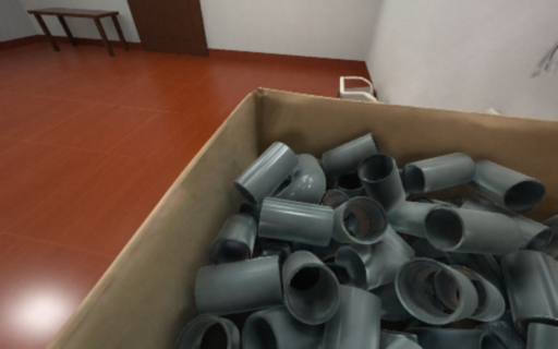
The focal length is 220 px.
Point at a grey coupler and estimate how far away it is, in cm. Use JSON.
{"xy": [373, 211], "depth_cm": 14.5}
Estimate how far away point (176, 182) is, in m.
0.11
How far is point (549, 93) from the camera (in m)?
0.50
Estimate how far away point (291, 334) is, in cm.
10.9
